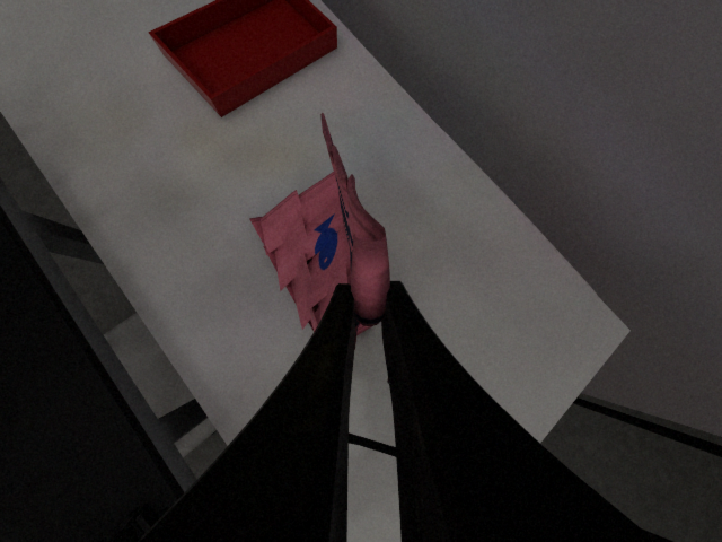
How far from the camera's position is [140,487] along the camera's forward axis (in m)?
0.262

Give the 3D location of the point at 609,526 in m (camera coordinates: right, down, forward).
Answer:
(0.028, 0.029, 0.026)

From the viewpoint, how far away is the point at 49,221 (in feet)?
1.278

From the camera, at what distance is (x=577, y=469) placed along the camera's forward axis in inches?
42.31

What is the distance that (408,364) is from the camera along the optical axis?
0.167 ft

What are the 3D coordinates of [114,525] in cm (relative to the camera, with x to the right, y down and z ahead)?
(-27.6, 28.5, 25.3)

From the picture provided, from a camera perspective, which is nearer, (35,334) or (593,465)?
(35,334)

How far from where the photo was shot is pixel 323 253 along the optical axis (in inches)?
10.17

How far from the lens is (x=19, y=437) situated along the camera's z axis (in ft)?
0.857

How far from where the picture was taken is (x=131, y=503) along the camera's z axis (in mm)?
258

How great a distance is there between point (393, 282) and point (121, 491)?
420 millimetres

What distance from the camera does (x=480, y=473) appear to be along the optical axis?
31mm

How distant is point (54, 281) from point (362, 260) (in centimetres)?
51.2

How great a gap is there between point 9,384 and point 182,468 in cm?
22.4

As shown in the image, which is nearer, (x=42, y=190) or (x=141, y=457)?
(x=141, y=457)

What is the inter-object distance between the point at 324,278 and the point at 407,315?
0.567 feet
